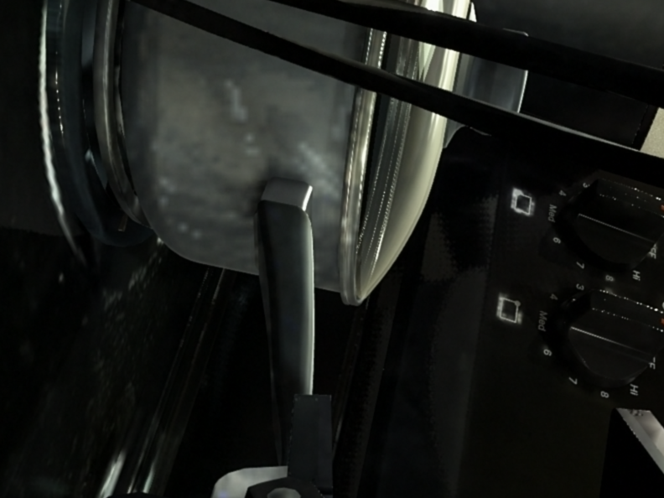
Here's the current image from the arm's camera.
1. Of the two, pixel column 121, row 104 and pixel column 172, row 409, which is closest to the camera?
pixel column 121, row 104
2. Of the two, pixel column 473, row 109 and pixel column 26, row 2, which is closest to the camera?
pixel column 473, row 109
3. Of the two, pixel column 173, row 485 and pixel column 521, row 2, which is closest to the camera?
pixel column 173, row 485
